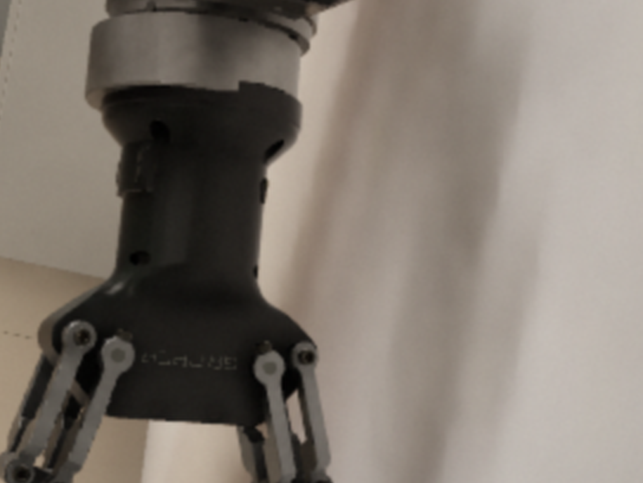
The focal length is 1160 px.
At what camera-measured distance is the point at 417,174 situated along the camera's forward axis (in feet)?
1.694

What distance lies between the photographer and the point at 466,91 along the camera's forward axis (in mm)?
465

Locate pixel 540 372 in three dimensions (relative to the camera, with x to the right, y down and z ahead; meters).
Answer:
(0.060, 0.036, 0.325)

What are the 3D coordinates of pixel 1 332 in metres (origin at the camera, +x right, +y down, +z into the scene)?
(-0.639, 0.181, 2.280)

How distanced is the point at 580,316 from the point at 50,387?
0.161 meters

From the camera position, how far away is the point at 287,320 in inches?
15.65

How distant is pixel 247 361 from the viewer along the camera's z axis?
0.389m

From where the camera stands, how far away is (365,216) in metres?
0.608

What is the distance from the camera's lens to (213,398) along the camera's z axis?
0.384 meters

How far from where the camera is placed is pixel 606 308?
0.957 ft

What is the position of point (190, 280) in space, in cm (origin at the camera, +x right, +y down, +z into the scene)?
(-4.3, 1.3, 37.4)

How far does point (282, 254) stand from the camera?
0.883 m

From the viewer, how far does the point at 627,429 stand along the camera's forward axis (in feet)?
0.875
